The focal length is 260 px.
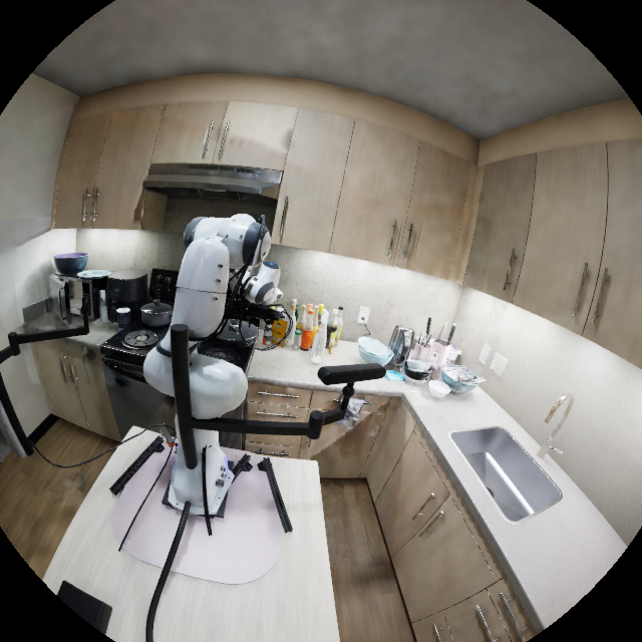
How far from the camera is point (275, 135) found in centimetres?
109.6

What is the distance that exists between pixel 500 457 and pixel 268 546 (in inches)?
45.79

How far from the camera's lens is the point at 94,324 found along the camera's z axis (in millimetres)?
1214

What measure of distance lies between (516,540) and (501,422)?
0.743 metres

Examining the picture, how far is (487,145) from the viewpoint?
1120 millimetres

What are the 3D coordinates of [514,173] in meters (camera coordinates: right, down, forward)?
(0.981, -0.752, 0.929)

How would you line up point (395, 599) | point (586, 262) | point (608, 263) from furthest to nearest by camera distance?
point (395, 599) → point (586, 262) → point (608, 263)

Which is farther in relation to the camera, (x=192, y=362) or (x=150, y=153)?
(x=150, y=153)

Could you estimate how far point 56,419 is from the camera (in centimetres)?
122.7

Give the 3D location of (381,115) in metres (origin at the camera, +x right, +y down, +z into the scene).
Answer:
(0.333, -1.127, 1.109)

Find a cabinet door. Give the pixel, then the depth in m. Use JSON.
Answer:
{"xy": [259, 141], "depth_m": 1.098}

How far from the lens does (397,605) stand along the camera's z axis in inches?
28.74

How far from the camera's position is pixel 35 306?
1.010 m

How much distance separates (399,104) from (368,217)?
0.738 meters

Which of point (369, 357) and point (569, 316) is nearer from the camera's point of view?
point (569, 316)

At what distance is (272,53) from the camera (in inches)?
30.16

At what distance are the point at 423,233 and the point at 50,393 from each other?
272.1 cm

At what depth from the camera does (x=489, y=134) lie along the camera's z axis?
1066 millimetres
